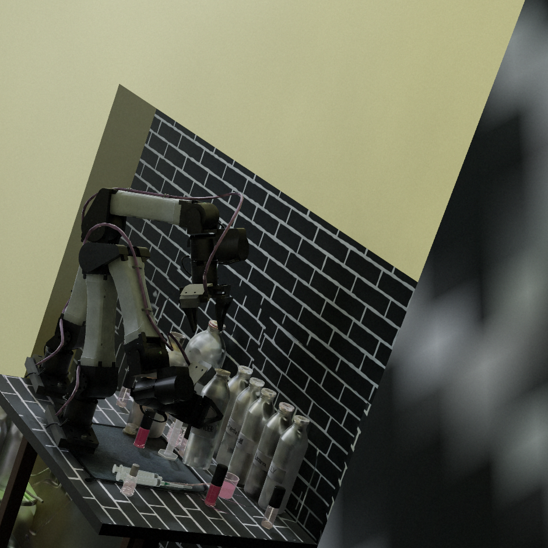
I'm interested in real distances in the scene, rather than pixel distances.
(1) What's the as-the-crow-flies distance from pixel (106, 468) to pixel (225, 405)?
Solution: Approximately 0.28 m
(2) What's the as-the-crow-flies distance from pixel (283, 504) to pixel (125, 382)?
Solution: Approximately 0.54 m
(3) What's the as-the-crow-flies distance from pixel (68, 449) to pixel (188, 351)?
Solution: Approximately 0.49 m
